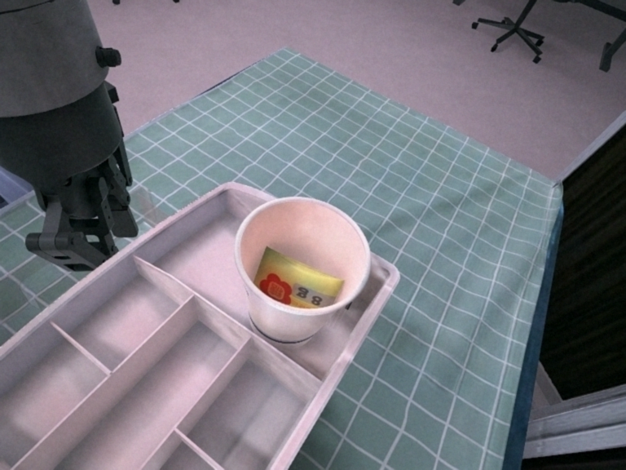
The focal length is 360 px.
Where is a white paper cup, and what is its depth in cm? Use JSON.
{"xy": [291, 231], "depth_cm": 23.5}
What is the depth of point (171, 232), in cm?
26.7
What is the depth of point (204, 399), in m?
0.198
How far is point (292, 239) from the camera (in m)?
0.241
